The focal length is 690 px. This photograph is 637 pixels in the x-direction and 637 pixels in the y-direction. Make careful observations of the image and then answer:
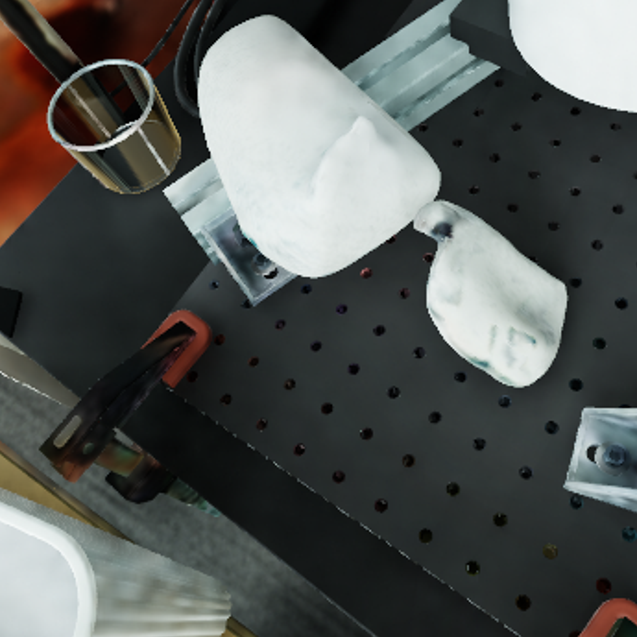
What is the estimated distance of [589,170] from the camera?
391 millimetres

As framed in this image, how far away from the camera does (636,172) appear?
0.39 meters

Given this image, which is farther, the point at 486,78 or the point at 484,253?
the point at 486,78

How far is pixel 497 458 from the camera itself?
34.2 centimetres

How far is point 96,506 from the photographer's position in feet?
3.96

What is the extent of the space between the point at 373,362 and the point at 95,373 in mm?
170

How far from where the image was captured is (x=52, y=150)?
0.69m

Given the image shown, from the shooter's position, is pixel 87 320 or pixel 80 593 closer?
pixel 80 593

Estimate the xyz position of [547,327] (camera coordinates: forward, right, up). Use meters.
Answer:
(0.345, 0.114, -0.004)

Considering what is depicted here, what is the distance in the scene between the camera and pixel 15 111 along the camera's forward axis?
24.41 inches

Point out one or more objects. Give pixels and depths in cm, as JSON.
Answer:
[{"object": "cup", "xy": [100, 126], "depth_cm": 47.6}]

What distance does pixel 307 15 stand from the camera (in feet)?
1.58

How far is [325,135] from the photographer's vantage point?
314 millimetres

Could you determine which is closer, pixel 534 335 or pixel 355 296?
pixel 534 335

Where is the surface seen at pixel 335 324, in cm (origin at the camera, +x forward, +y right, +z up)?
(38.7, 0.9, -0.2)

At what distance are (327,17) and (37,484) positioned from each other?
0.37 metres

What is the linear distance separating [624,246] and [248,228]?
0.20 m

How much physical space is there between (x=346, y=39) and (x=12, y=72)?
0.30m
